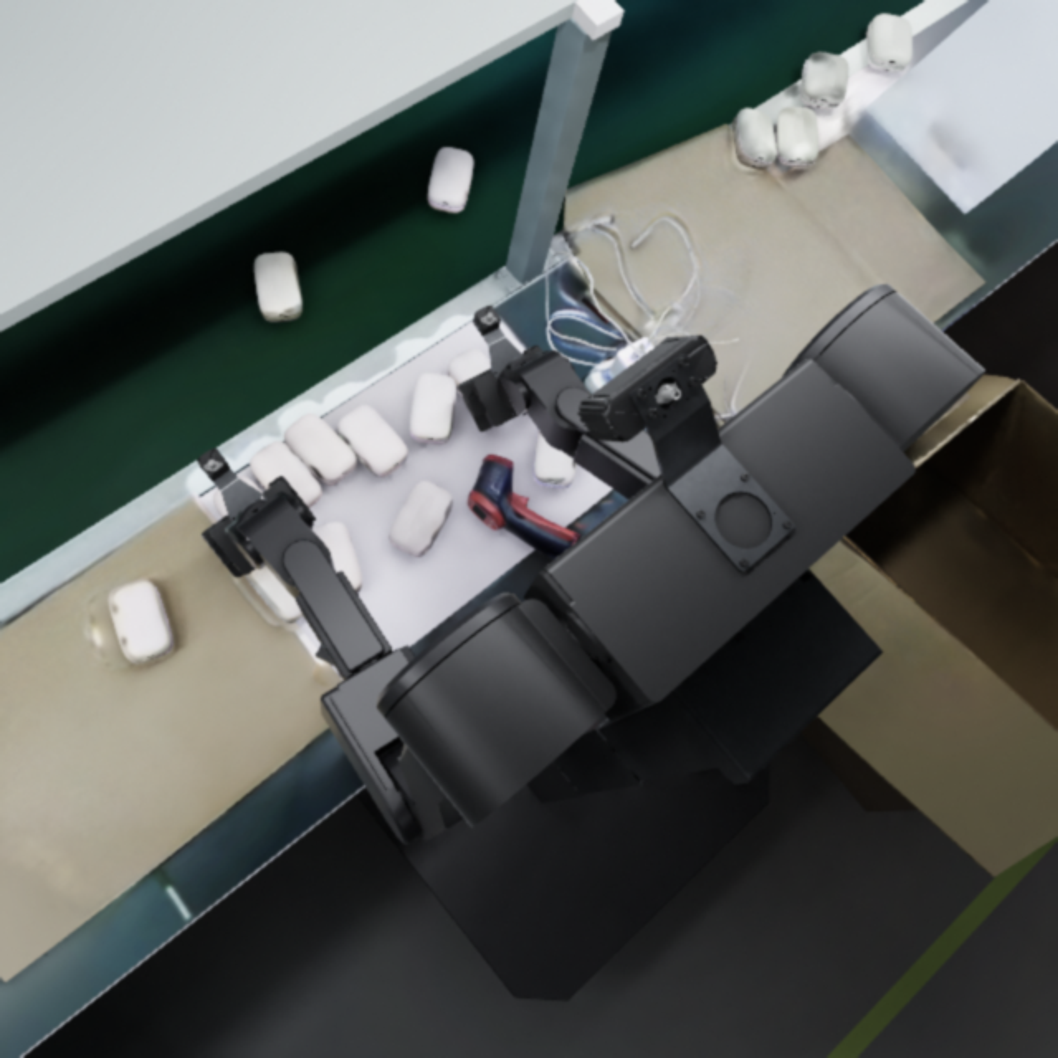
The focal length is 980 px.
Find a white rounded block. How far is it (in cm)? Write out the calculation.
Pixel: (427, 498)
Edges: (404, 548), (438, 486)
Apparent size = √((438 - 404)² + (548 - 486)²) = 71 px
Physical size ≈ 9.3 cm
Depth = focal length × physical size / apparent size = 980 × 9.3 / 71 = 128.4 cm
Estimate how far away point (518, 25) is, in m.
0.927
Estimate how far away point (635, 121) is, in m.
1.524
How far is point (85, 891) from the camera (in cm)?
109.5
